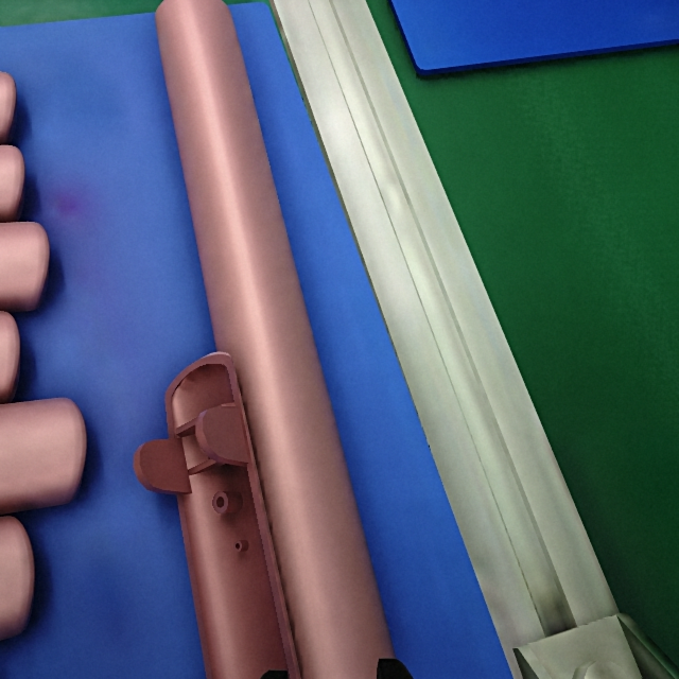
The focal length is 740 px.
[request] Check: point <414, 276> nearer than 40 cm to camera? (yes/no)
[reply] yes
[request] Check: point <279, 145> nearer than 50 cm to camera? (yes/no)
[reply] yes
[request] Check: point <168, 318> nearer than 30 cm to camera? (yes/no)
[reply] yes
[request] Check: point <567, 106> nearer than 16 cm to camera? (yes/no)
[reply] no
[request] Check: point <624, 568> nearer than 50 cm to camera? (yes/no)
[reply] yes
